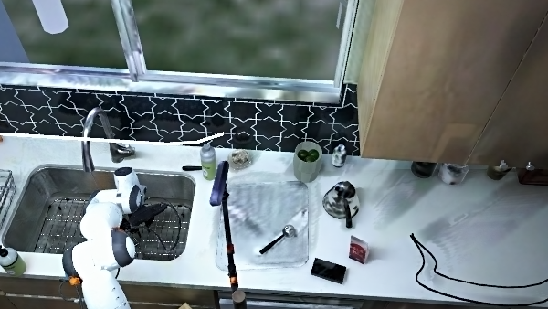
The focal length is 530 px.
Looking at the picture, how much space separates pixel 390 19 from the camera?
4.718ft

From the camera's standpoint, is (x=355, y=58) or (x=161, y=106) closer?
(x=355, y=58)

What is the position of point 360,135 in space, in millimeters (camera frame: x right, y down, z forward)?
(304, -66, 1850)

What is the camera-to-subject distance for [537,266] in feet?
6.76

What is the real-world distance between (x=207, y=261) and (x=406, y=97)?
3.255 ft

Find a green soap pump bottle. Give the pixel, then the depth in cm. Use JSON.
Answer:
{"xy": [14, 266], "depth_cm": 191.2}

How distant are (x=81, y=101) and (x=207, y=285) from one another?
912mm

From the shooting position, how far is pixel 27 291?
7.074 ft

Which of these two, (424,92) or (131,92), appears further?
(131,92)

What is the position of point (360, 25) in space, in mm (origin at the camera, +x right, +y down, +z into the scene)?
(291, -436, 1775)

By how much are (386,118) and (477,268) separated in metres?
0.82

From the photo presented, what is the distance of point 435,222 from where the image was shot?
7.105ft

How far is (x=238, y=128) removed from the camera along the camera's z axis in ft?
7.37

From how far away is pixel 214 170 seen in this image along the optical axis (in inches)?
86.97

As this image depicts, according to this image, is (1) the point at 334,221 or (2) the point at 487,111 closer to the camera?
(2) the point at 487,111

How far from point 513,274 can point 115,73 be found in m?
1.76

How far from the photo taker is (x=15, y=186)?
221.3cm

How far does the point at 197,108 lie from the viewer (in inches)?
84.96
